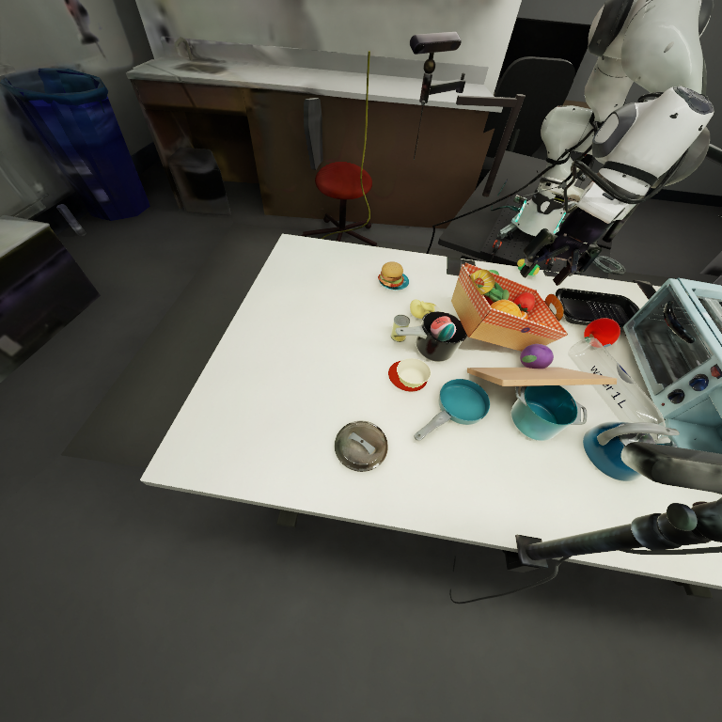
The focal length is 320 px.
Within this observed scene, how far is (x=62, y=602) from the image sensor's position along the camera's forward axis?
108.9 cm

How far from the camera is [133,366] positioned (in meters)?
1.704

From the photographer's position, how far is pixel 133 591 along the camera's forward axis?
111.7 cm

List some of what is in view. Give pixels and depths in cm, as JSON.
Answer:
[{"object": "cream bowl", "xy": [408, 369], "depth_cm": 81.4}, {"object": "red checkered box", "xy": [476, 303], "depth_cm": 76.8}, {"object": "red seat", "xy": [340, 179], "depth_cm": 212.6}, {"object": "black saucepan", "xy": [428, 344], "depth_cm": 80.8}, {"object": "light brown slab", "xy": [494, 374], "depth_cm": 72.5}, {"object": "dark pot lid", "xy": [353, 438], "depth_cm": 67.8}]

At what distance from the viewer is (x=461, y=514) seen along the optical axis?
24.26 inches

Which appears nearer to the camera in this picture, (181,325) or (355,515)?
(355,515)

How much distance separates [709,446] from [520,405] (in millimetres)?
404

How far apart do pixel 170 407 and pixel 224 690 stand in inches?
43.12

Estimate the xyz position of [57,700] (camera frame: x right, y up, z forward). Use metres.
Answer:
(-0.890, -0.997, 0.949)

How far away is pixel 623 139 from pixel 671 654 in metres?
1.602

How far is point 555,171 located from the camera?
1.114m

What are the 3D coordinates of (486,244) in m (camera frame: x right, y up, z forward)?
(0.508, 0.470, 1.309)

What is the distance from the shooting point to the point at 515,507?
63.1cm

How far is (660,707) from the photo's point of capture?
1018 mm

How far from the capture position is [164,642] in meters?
1.042

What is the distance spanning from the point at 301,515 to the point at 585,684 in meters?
1.081

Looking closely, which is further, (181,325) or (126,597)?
(181,325)

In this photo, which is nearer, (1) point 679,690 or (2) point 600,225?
(2) point 600,225
